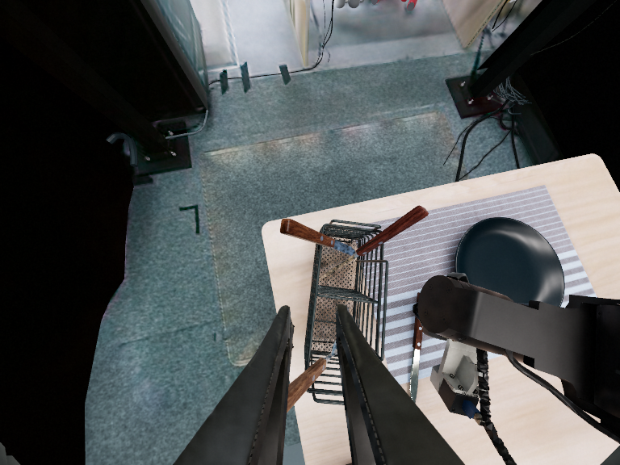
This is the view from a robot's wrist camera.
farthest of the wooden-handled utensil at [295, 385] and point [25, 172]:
Point [25, 172]
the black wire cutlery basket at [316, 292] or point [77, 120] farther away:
Point [77, 120]
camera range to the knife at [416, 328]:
34.1 cm
